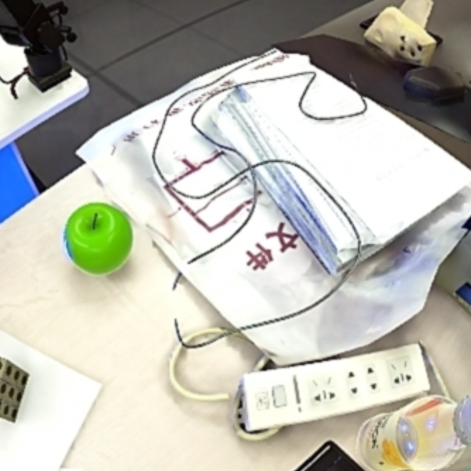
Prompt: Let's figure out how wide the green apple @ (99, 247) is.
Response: About 7.6 cm across.

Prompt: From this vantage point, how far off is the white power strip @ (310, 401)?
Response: About 36.4 cm from the camera.

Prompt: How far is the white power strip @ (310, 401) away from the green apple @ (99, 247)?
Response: approx 26.0 cm

